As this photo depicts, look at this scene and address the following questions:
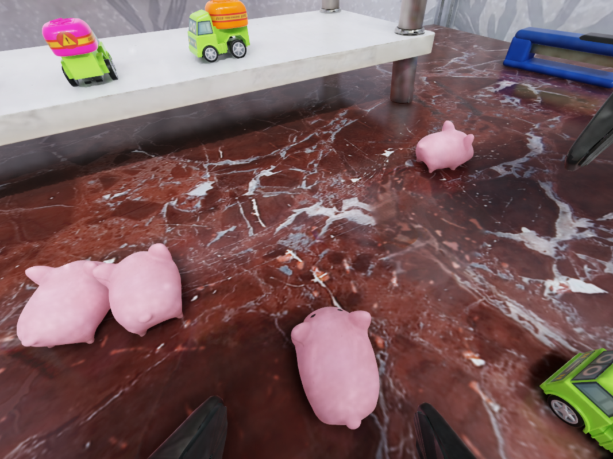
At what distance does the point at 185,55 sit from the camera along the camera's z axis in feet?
0.83

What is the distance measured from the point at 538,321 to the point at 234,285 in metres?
0.15

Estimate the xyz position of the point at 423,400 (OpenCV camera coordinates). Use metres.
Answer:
(0.047, 0.069, 0.112)

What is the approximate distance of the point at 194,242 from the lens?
185mm

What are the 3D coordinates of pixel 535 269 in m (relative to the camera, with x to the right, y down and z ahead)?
(0.126, 0.023, 0.150)

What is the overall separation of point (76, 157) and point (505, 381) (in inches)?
14.01

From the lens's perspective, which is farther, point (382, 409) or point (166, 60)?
point (166, 60)

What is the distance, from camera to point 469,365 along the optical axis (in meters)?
0.12

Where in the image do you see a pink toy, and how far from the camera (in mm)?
[341, 393], 95 mm

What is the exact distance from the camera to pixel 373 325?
136 millimetres

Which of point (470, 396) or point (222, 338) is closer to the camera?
point (470, 396)

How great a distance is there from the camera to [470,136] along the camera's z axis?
20.1 centimetres

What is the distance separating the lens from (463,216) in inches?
7.25

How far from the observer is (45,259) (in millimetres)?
184

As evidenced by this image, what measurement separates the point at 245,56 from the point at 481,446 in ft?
0.95

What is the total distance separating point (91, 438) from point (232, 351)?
0.186 feet

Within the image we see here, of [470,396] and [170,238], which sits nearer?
[470,396]

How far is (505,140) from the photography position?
0.814ft
